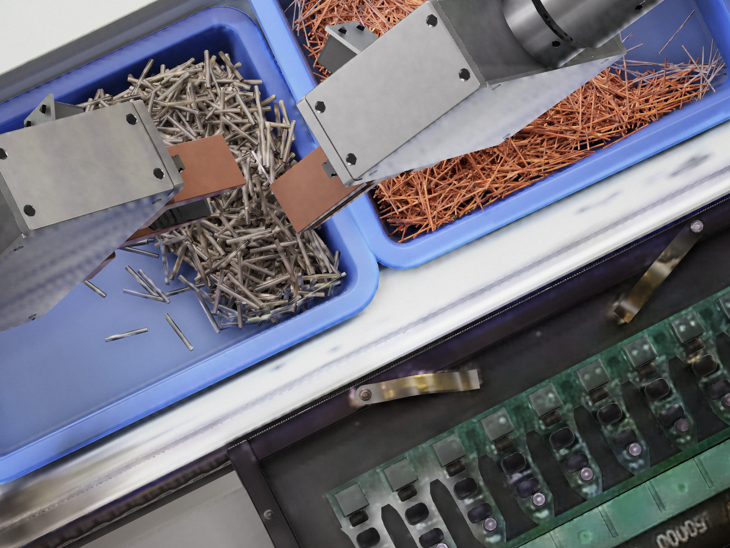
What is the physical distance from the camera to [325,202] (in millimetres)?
1121

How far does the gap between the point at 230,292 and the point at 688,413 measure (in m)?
0.25

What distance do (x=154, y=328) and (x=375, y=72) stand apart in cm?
28.8

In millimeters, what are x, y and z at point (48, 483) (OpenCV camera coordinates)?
(-164, 109, 1249)

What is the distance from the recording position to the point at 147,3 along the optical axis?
124.8cm

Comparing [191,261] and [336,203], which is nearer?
[336,203]

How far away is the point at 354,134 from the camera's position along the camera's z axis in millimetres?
1033

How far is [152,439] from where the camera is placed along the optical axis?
49.39 inches

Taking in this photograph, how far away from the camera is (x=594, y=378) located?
1261mm

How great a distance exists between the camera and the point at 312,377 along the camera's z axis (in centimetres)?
126.7

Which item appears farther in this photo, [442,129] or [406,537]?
[406,537]

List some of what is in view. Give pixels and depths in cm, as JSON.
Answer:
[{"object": "green fixture board", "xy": [603, 394], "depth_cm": 126.3}, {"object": "black fixture pallet", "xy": [357, 425], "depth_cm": 126.2}]

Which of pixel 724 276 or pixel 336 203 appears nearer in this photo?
pixel 336 203

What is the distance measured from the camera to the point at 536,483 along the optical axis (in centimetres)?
125.4

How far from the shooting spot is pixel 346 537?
1.25 m

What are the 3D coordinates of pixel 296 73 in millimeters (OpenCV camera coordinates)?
(-35, -103, 1242)

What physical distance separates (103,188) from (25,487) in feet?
0.95

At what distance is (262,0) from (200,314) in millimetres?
167
